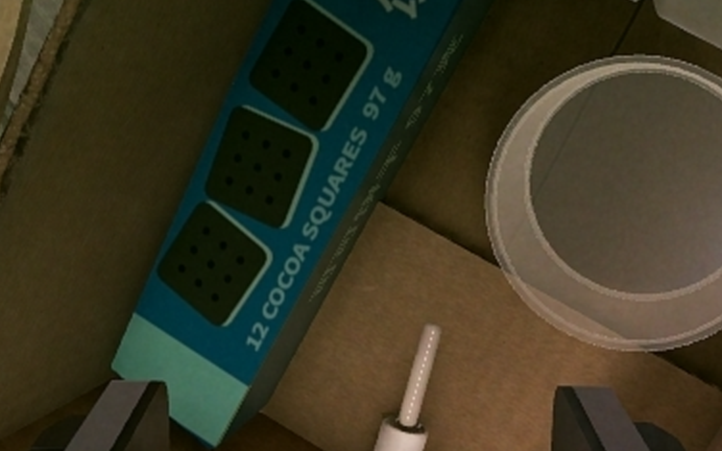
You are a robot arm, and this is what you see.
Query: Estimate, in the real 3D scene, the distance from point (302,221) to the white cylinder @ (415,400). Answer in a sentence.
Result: I'd say 8.2 cm.
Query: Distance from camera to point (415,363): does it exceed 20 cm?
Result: yes
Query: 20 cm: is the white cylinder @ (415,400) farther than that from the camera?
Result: yes
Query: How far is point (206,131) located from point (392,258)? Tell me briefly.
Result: About 8.1 cm.
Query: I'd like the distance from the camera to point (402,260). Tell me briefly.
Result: 39.0 cm or so.
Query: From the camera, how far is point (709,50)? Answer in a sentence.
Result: It's about 35.8 cm away.
